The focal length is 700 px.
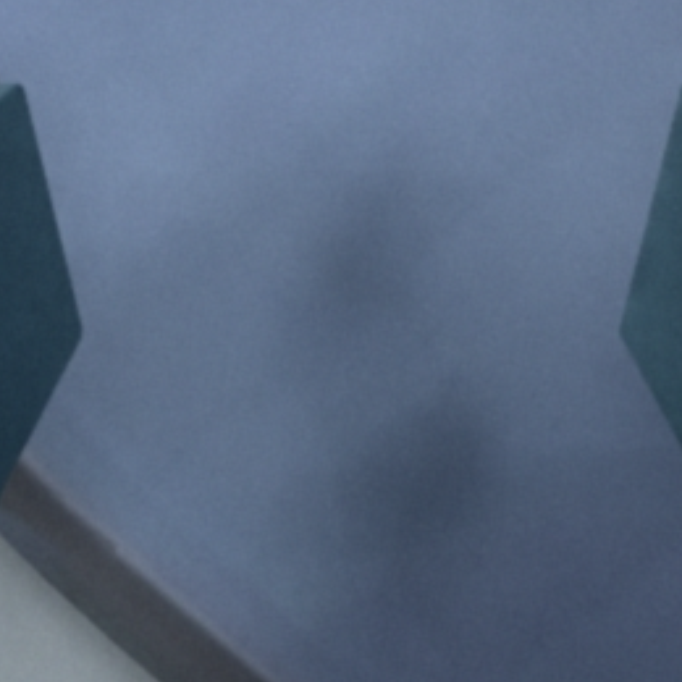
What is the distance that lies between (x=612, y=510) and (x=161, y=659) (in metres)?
0.085

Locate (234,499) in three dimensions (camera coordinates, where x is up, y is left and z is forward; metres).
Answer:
(-0.027, 0.019, 0.129)

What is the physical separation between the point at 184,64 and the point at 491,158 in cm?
5.7

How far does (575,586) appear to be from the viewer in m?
0.131

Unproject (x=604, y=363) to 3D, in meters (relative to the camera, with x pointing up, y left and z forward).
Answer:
(-0.003, -0.047, 0.125)

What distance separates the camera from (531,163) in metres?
0.120

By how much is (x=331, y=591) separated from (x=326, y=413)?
0.104 feet

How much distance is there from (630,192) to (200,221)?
0.251ft

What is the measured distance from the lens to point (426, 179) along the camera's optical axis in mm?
121

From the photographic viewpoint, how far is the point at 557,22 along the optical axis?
4.59 inches

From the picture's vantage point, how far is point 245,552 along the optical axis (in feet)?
0.427

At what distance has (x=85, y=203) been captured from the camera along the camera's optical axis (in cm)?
12.1

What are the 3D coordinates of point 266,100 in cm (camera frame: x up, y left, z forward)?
(4.3, 1.3, 11.9)

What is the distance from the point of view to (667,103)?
0.119 m

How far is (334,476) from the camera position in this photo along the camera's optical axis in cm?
12.8

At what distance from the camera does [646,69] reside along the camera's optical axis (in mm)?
118

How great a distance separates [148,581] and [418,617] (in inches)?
1.91
